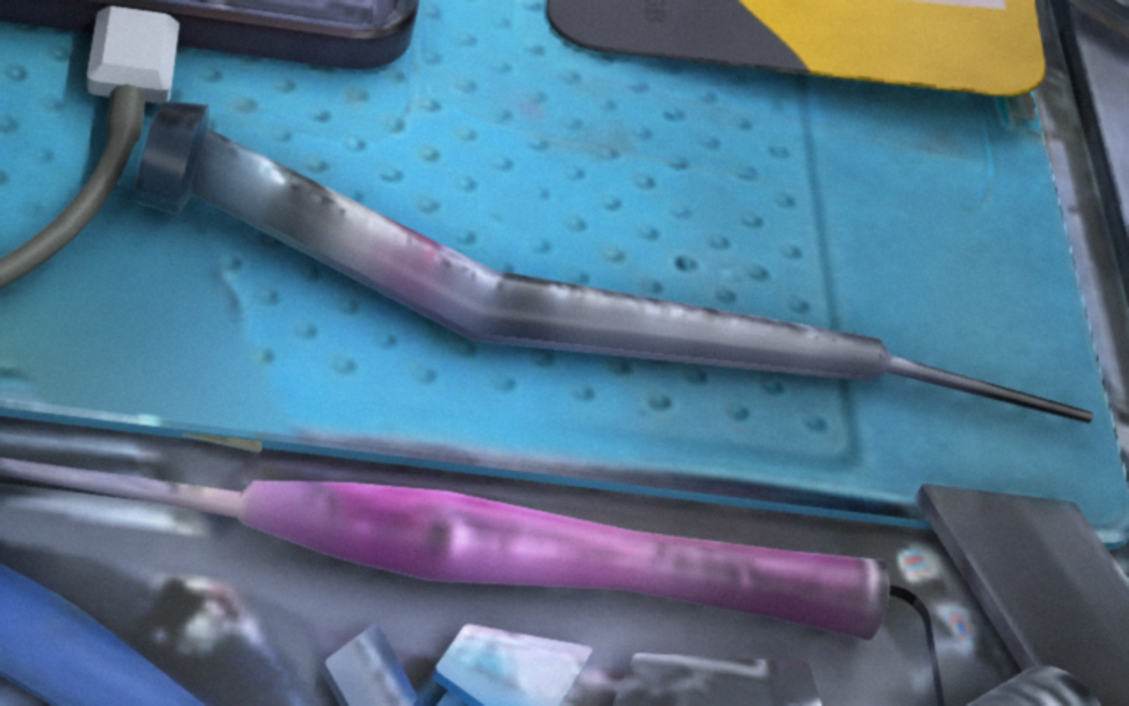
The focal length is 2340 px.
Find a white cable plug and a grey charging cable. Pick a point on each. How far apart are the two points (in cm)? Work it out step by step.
White cable plug: at (118, 40), depth ≈ 31.5 cm
Grey charging cable: at (125, 105), depth ≈ 30.9 cm
Offset across the image ≈ 1.0 cm
Depth offset = 31.5 − 30.9 = 0.6 cm
Straight-line distance = √(offset across the image² + depth offset²) = √(1.0² + 0.6²) = 1.2 cm
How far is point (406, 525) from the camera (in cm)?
27.2
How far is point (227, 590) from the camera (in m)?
0.274
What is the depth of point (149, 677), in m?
0.261
